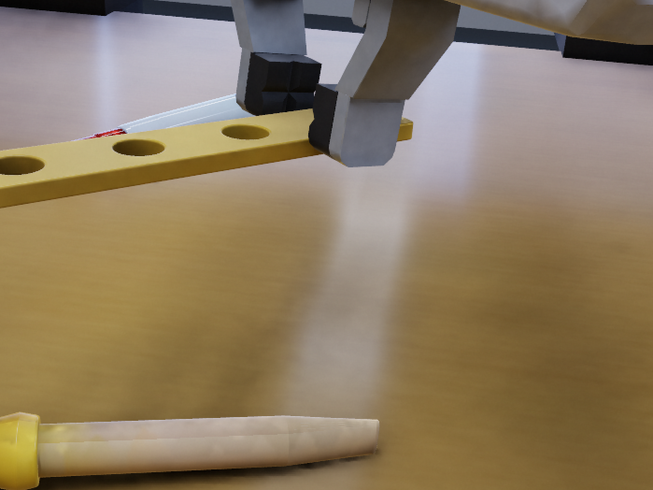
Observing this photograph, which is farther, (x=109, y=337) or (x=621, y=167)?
(x=621, y=167)

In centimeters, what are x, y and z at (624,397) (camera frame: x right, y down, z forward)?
(8.9, 4.6, 29.0)

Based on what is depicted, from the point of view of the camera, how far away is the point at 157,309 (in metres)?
0.323

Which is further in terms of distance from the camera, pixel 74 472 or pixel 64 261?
pixel 64 261

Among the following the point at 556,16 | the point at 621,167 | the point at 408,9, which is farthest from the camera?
the point at 621,167

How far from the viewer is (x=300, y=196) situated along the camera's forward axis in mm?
417

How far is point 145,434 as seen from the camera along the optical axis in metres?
0.238

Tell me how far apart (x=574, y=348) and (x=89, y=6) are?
50.9 centimetres

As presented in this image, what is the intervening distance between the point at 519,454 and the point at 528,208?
0.176 metres

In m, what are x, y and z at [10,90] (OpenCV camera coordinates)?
(-0.174, -0.085, 0.531)

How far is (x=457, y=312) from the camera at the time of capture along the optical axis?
0.332 meters

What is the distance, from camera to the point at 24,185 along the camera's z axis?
20.8cm

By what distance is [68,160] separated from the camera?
0.730ft

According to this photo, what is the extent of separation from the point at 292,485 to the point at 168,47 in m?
0.444

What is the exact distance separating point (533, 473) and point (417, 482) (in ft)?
0.105

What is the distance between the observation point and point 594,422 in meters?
0.278

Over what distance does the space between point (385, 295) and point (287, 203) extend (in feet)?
0.283

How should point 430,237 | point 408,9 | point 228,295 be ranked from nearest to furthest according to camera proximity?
point 408,9 < point 228,295 < point 430,237

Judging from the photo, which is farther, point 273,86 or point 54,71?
point 54,71

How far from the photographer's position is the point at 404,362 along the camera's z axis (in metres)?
0.301

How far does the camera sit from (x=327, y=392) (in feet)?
0.932

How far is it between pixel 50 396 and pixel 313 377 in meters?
0.076

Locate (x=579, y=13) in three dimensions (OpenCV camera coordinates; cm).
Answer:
(4.4, -4.0, 16.7)
